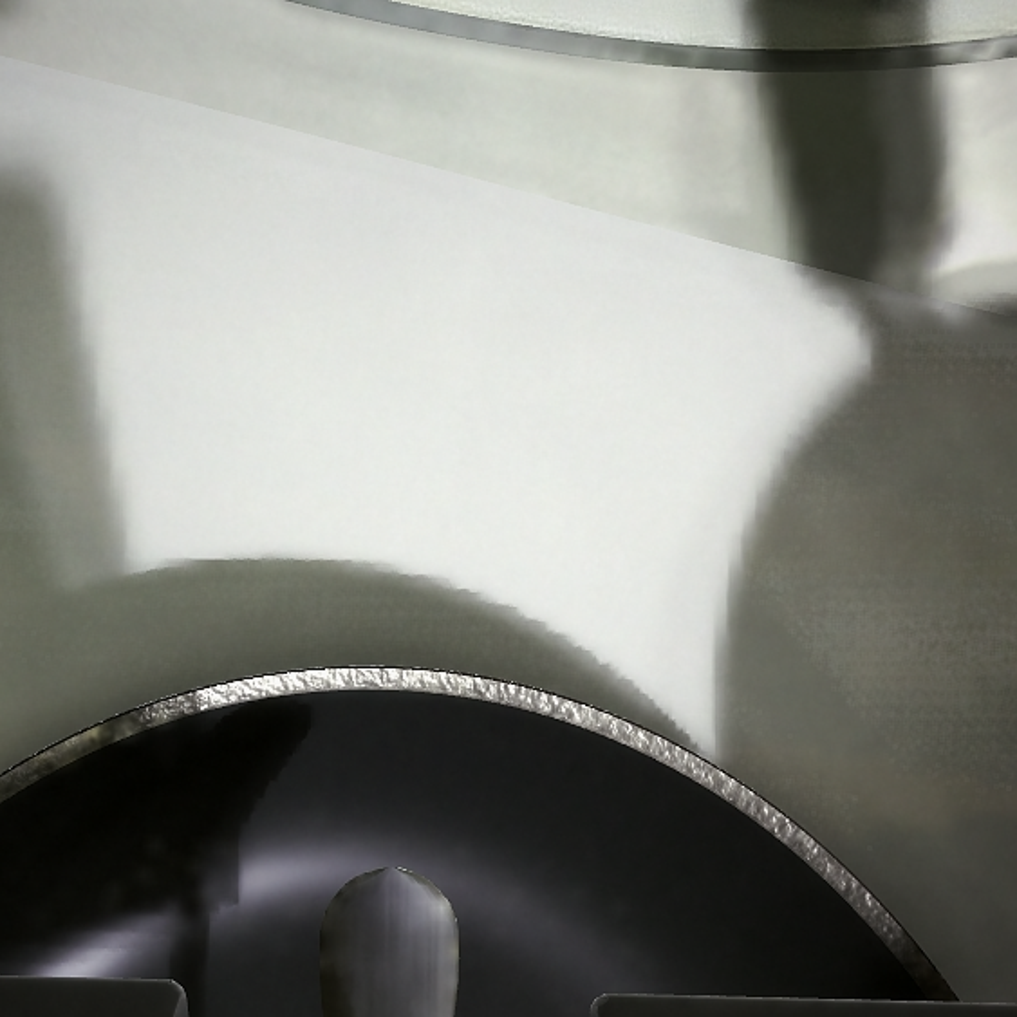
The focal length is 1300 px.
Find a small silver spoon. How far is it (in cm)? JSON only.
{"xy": [385, 923], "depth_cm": 15.6}
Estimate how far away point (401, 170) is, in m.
0.27
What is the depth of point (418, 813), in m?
0.22
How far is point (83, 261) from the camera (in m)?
0.26
